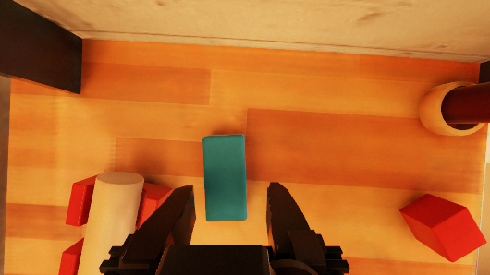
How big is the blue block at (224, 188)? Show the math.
Real span ≈ 6.0 cm
Opposite edges: (223, 134), (226, 221)
Apparent span = √((226 − 223)² + (221 − 134)²) = 87 px
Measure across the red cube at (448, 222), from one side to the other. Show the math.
Real span ≈ 4.3 cm
Opposite edges: (418, 240), (468, 211)
Apparent span = √((468 − 418)² + (240 − 211)²) = 58 px
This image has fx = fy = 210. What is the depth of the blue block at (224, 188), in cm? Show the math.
Depth = focal length × real span ÷ apparent span = 210 × 6.0 ÷ 87 = 14.5 cm
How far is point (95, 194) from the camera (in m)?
0.132
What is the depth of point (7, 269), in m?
0.172
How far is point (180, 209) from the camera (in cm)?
10.0
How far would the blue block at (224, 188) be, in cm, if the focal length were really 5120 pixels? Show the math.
Depth = focal length × real span ÷ apparent span = 5120 × 6.0 ÷ 87 = 353.1 cm
